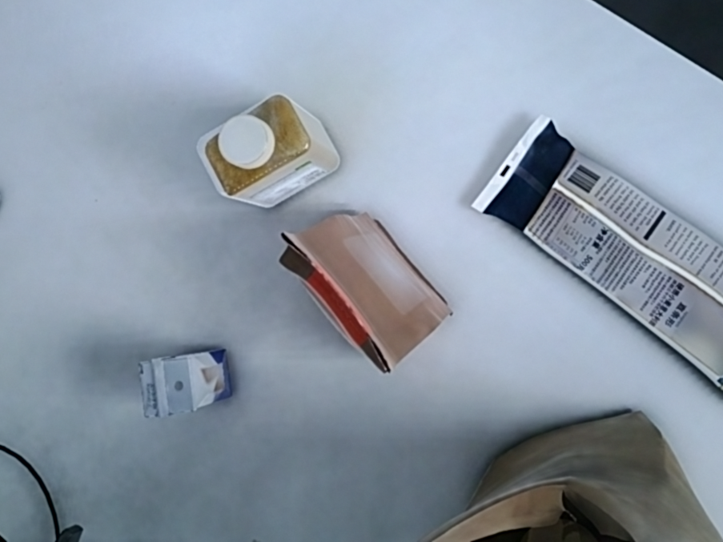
Prompt: Is the small paper pouch small enough across to fit a 6 centimeters opening?
A: Yes
B: No
Response: B: No

Prompt: Now find how far the food package at (x=660, y=275) is from the small paper pouch at (x=379, y=302).
A: 104 centimeters
B: 23 centimeters
C: 49 centimeters
Response: B: 23 centimeters

Prompt: Tell me the distance from the viewpoint to the small paper pouch.
A: 297 centimeters
B: 77 centimeters
C: 152 centimeters
Response: B: 77 centimeters

